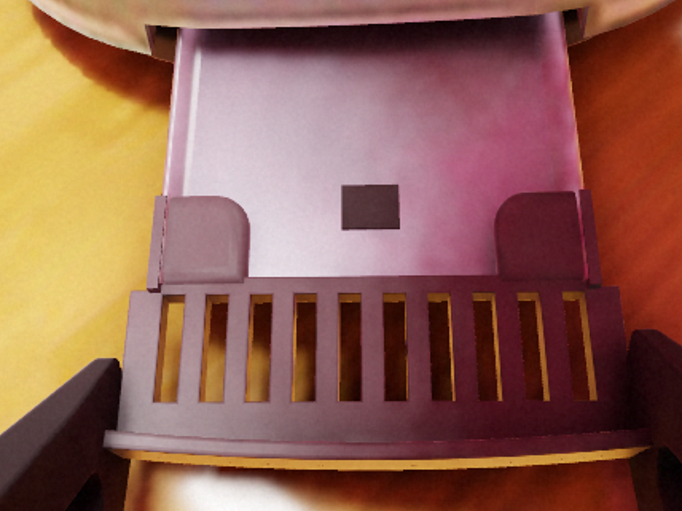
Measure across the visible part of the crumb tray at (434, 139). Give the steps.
Physical size ≈ 6.2 cm
Edges: (150, 255), (595, 236)
Size in the image = √((595 − 150)² + (255 − 236)²) = 445 px
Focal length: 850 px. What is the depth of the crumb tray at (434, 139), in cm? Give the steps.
Depth = focal length × physical size / size in the image = 850 × 6.2 / 445 = 11.8 cm
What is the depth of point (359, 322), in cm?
13.6
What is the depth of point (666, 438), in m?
0.097
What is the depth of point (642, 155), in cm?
14.7
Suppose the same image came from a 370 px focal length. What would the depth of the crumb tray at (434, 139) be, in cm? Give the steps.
Depth = focal length × physical size / size in the image = 370 × 6.2 / 445 = 5.2 cm
